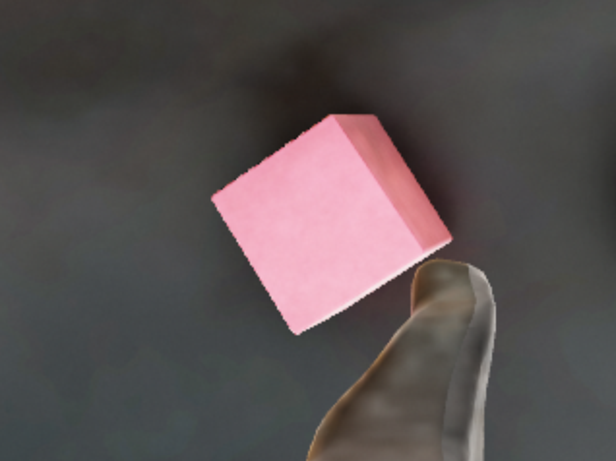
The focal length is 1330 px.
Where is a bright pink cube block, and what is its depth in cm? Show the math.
Position in the image: (312, 225)
Edges: (284, 146), (375, 289)
Apparent size = √((375 - 284)² + (289 - 146)²) = 169 px
Real size ≈ 3.7 cm
Depth = focal length · real size / apparent size = 1330 · 3.7 / 169 = 29.1 cm
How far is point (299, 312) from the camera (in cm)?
29.4
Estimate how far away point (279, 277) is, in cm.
29.4
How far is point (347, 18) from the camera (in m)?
0.325
